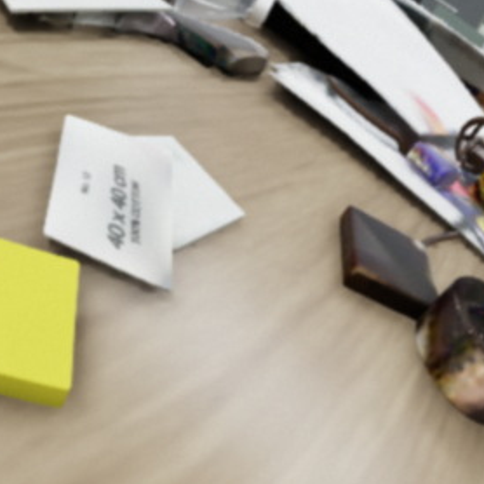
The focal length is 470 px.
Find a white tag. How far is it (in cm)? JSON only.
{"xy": [121, 215], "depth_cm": 12.7}
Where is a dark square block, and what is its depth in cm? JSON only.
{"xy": [376, 263], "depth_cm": 15.6}
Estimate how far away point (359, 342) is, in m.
0.135
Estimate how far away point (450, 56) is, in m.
0.555
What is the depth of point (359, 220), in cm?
17.5
